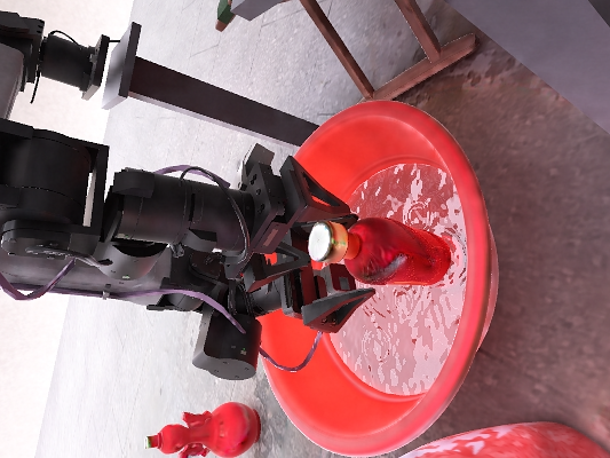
depth difference (the red gourd bottle at pixel (x=237, y=426) farther than the surface at (x=197, y=87)) (inches) ... 6.8
depth difference (the surface at (x=314, y=95) farther than the wooden stool at pixel (x=434, y=54)) (inches) ... 13.2
depth difference (the surface at (x=311, y=423) farther than the surface at (x=129, y=189)) (inches) ... 8.8
depth difference (the surface at (x=270, y=449) farther than the surface at (x=547, y=149)) (inches) ... 15.5
the surface at (x=568, y=107) distance from lens (inches) ... 18.2
the surface at (x=270, y=449) / the red gourd bottle at pixel (x=237, y=426) distance (inches) ... 3.5
